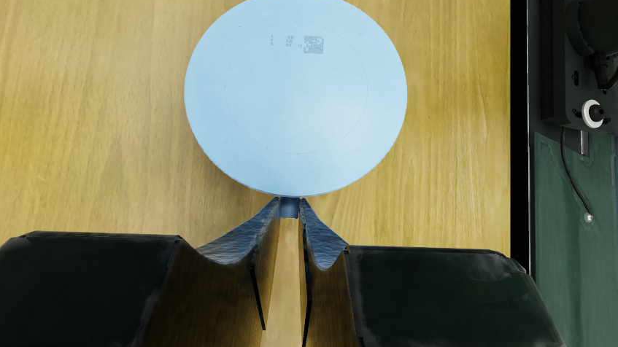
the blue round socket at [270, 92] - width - 104 mm
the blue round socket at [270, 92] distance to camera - 135 mm
